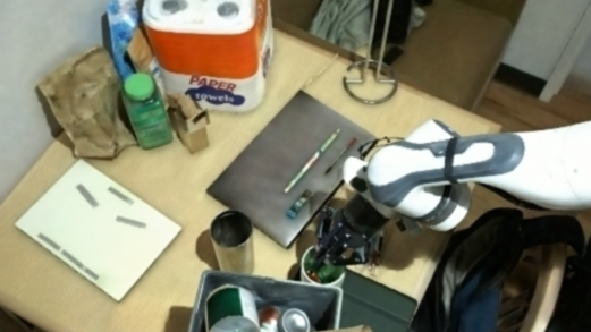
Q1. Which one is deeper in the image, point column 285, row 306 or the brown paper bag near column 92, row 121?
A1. brown paper bag near column 92, row 121

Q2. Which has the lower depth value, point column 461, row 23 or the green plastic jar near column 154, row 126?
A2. green plastic jar near column 154, row 126

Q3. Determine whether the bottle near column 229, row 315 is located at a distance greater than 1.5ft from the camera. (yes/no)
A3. yes

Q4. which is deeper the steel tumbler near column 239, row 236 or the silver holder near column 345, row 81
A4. silver holder

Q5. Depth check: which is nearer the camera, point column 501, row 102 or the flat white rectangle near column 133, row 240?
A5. flat white rectangle near column 133, row 240

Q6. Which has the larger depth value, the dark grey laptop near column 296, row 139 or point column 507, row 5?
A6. point column 507, row 5

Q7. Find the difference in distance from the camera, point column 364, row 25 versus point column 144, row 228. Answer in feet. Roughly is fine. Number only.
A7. 2

